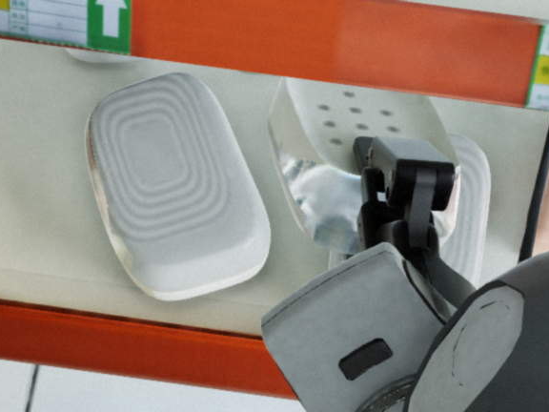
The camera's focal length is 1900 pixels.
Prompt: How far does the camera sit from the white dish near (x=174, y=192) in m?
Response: 1.097 m from the camera.

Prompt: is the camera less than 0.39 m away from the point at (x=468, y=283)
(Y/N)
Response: N

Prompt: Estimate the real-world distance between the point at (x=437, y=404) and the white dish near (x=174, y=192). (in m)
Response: Somewhere around 0.442 m.

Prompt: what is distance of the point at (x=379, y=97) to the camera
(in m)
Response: Its depth is about 1.001 m.

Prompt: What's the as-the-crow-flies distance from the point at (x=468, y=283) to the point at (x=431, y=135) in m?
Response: About 0.152 m, straight-line.

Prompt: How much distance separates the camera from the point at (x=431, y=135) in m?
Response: About 0.970 m from the camera.

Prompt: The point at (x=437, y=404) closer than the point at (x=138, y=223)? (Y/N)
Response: Y

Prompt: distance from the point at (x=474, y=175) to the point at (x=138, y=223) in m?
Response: approx 0.195 m

